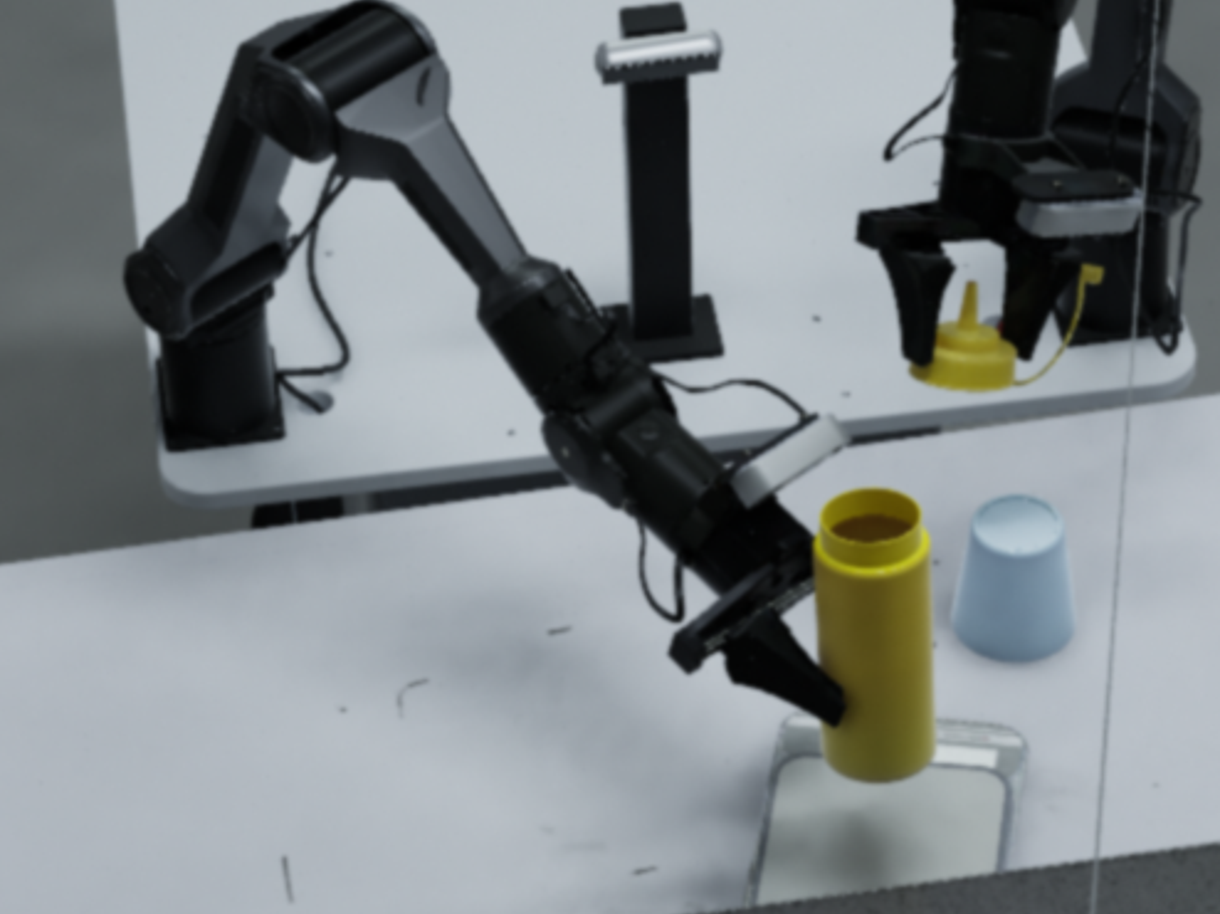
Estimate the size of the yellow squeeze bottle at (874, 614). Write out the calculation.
Physical size ≈ 16.8 cm
Edge pixels: (869, 487), (881, 782)
Apparent size = √((881 − 869)² + (782 − 487)²) = 295 px
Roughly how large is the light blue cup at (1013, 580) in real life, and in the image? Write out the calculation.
Physical size ≈ 10.2 cm
Edge pixels: (1013, 494), (1013, 662)
Apparent size = 662 − 494 = 168 px
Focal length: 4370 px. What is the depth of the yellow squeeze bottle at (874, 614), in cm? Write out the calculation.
Distance = focal length × physical size ÷ apparent size = 4370 × 16.8 ÷ 295 = 248.9 cm
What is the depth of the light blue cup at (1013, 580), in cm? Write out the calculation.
Distance = focal length × physical size ÷ apparent size = 4370 × 10.2 ÷ 168 = 265.3 cm
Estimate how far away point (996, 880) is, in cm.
239.7
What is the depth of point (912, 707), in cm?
240.4
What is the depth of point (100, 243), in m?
4.25
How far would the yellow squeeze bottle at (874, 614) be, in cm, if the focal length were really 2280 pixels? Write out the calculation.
Distance = focal length × physical size ÷ apparent size = 2280 × 16.8 ÷ 295 = 129.8 cm
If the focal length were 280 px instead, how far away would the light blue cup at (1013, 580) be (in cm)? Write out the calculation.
Distance = focal length × physical size ÷ apparent size = 280 × 10.2 ÷ 168 = 17.0 cm
